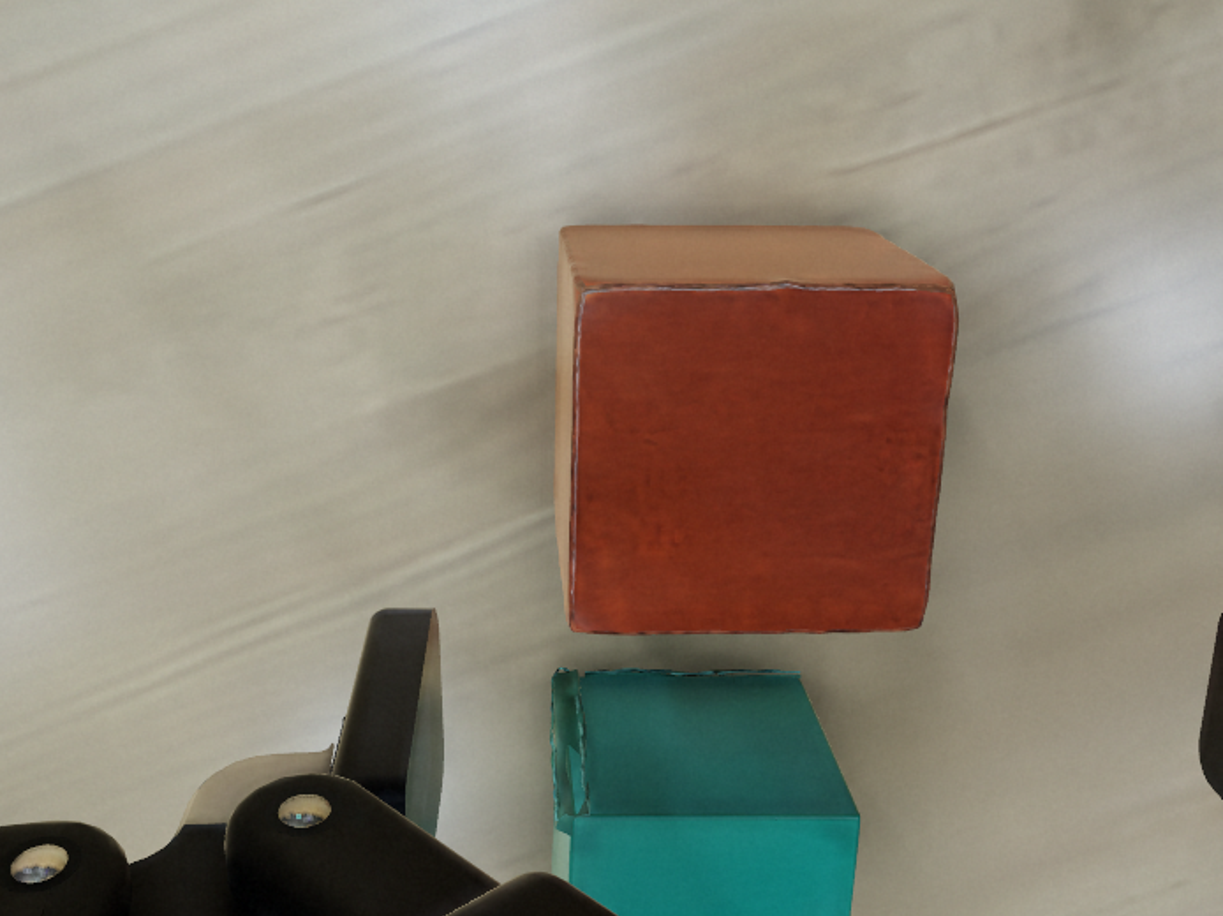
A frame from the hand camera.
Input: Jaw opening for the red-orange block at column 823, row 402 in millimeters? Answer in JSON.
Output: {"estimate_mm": 53}
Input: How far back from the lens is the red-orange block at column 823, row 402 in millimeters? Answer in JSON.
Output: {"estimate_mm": 182}
